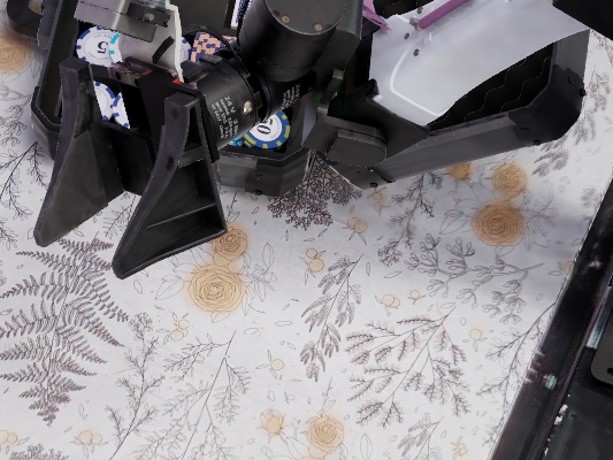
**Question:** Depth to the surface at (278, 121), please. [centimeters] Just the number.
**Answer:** 211

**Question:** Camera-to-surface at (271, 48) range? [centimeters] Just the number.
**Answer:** 182

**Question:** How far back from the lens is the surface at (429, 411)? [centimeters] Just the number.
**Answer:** 204

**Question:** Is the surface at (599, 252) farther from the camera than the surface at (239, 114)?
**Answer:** Yes

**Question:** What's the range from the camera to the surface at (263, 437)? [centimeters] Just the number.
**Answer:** 202

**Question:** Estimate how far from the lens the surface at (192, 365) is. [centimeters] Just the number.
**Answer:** 205

